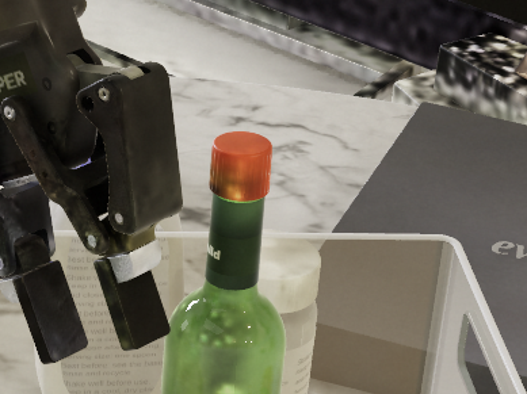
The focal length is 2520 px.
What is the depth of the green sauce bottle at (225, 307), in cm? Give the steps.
Actual span ≈ 4.2 cm
Opposite edges: (177, 305), (278, 311)
Span in pixels = √((278 − 177)² + (311 − 305)²) = 101 px
Distance from the camera = focal length × actual span ÷ span in pixels = 2520 × 4.2 ÷ 101 = 104.8 cm
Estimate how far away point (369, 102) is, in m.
1.492
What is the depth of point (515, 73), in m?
1.704
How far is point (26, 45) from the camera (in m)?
0.937
